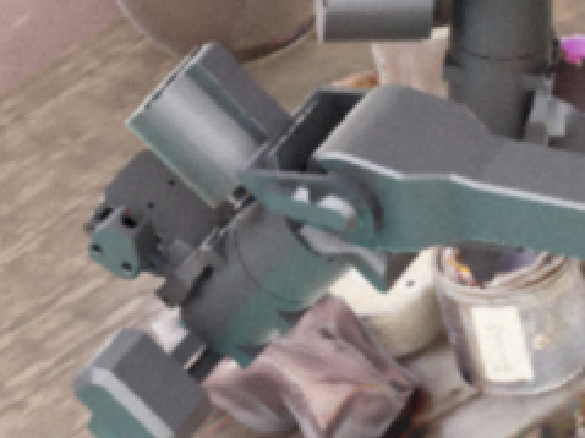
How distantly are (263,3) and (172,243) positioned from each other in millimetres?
799

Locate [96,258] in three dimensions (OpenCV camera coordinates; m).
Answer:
(-0.097, 0.019, 2.825)

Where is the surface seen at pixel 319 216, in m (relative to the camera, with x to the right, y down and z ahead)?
(0.013, -0.001, 2.718)

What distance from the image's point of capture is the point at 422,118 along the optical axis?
2721 millimetres

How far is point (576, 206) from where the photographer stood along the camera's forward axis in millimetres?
2657

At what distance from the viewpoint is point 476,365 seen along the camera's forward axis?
329.2cm

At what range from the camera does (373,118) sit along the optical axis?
8.934 ft

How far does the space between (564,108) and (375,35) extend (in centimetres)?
11.6

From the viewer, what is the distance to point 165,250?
282.0 centimetres

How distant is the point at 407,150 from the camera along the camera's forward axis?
2704mm

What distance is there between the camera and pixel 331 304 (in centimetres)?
329.5

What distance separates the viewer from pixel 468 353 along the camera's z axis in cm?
329.0

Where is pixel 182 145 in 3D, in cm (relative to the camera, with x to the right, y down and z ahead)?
(-5.3, -3.6, 276.5)

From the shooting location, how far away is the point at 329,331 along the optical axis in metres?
3.266
